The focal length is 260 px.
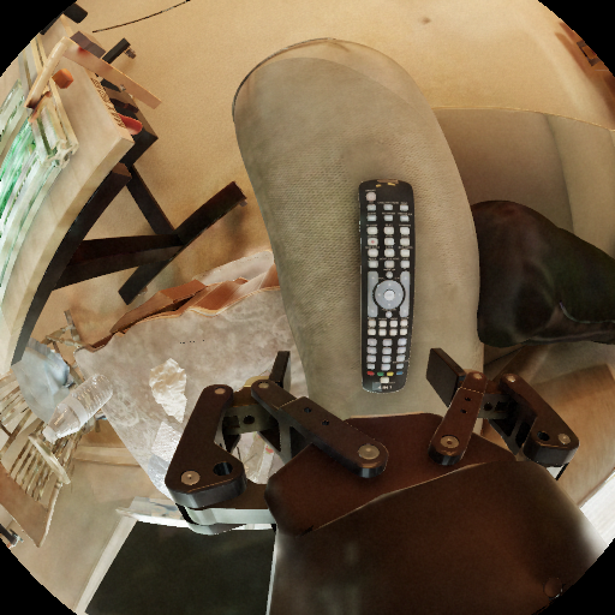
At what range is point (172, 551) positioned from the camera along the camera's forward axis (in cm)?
36.7

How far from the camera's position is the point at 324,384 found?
322mm

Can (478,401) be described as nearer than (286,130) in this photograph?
Yes

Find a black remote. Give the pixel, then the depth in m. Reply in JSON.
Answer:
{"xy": [378, 213], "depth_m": 0.210}

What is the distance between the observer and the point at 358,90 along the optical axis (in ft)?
0.653

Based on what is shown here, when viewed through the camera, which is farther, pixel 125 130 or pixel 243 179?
pixel 243 179

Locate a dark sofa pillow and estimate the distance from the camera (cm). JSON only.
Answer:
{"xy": [566, 284], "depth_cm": 19.3}

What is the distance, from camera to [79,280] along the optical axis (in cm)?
40.2

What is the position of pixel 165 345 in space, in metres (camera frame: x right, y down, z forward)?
(-0.256, 0.068, 0.426)

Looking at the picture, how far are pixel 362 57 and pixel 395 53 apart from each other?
992 mm

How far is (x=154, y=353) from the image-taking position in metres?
0.431

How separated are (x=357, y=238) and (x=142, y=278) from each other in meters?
0.889

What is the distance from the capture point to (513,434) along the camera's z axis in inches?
3.32

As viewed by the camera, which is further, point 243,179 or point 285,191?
point 243,179

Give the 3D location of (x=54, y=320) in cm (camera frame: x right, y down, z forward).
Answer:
(-144.7, 7.2, 102.3)

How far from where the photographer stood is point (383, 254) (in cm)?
21.6

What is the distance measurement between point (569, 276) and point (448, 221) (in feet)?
0.552

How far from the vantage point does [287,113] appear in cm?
21.5

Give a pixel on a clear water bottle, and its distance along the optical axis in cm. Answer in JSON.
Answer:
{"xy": [99, 384], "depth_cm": 41.5}

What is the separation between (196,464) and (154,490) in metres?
1.370

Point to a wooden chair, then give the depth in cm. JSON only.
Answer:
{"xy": [53, 459], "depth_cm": 43.1}
